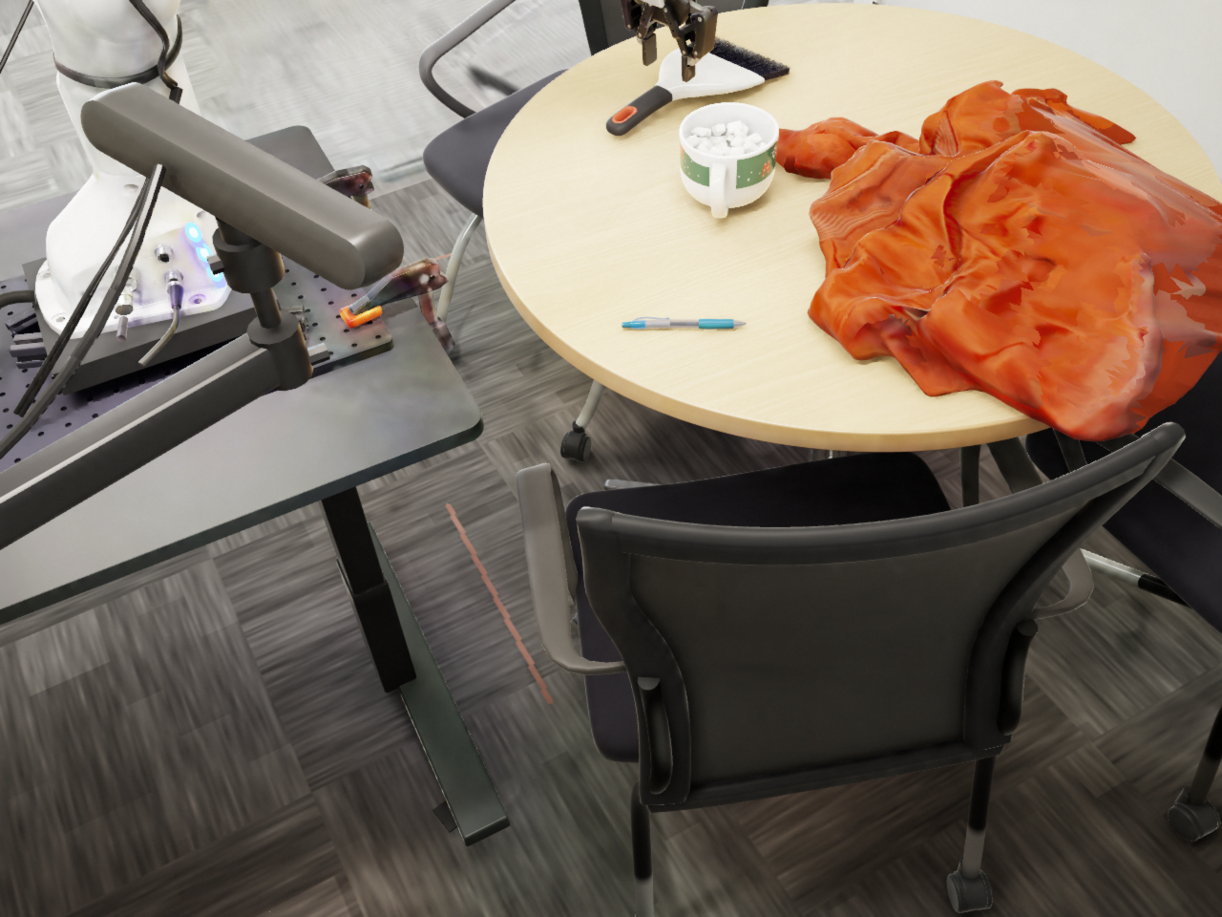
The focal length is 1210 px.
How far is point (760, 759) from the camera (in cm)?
124.7
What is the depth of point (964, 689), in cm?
123.5
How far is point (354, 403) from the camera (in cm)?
117.4
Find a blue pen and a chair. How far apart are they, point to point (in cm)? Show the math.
Blue pen: at (646, 325), depth ≈ 132.9 cm
Chair: at (725, 586), depth ≈ 99.2 cm
Gap in the image plane ≈ 25.8 cm
Depth gap = 132.9 - 99.2 = 33.7 cm
Distance = sqrt(gap in the image plane^2 + depth gap^2) = sqrt(25.8^2 + 33.7^2) = 42.4 cm
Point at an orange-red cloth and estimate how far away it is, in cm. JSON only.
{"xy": [1004, 192], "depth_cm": 126.9}
